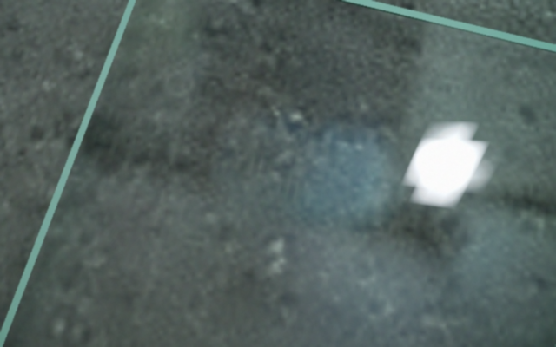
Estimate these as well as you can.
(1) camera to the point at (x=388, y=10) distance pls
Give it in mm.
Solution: 138 millimetres
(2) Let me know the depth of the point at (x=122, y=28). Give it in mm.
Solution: 138 millimetres
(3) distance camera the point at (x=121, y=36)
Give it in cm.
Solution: 14 centimetres
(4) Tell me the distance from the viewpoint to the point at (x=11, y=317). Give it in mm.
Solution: 122 millimetres
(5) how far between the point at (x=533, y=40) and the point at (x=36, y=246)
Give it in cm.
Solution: 11 centimetres
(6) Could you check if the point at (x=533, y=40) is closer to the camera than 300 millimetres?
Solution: Yes
